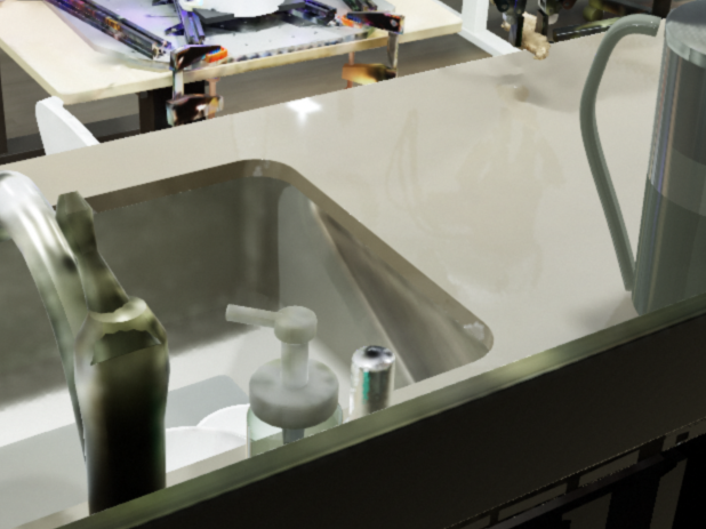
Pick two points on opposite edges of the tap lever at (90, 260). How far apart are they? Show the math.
Actual size ≈ 7.8 cm
Endpoints: (63, 194), (111, 312)
Size in the image = sqrt((111 - 63)^2 + (312 - 194)^2) = 127 px
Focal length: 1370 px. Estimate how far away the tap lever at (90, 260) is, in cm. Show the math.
Depth = focal length * actual size / size in the image = 1370 * 7.8 / 127 = 84.1 cm
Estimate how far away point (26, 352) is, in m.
1.363
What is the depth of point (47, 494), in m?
1.241
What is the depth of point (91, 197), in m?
1.286
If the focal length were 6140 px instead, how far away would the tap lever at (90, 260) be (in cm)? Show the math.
Depth = focal length * actual size / size in the image = 6140 * 7.8 / 127 = 377.1 cm
